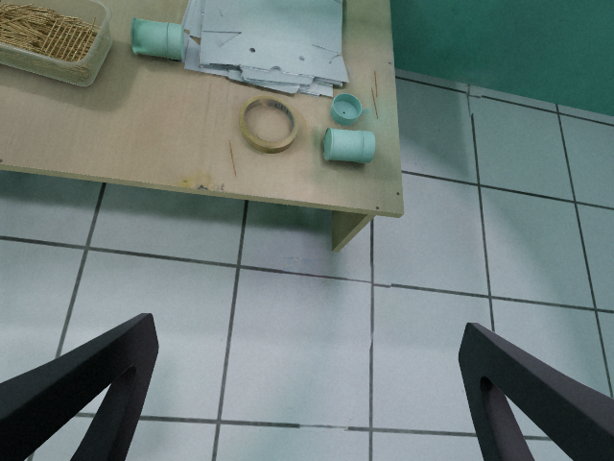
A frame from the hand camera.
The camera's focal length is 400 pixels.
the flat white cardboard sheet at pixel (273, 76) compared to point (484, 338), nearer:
point (484, 338)
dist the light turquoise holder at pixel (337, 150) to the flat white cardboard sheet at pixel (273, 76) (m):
0.17
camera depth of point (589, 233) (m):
1.05
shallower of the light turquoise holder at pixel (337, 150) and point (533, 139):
light turquoise holder at pixel (337, 150)
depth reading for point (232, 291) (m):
0.80
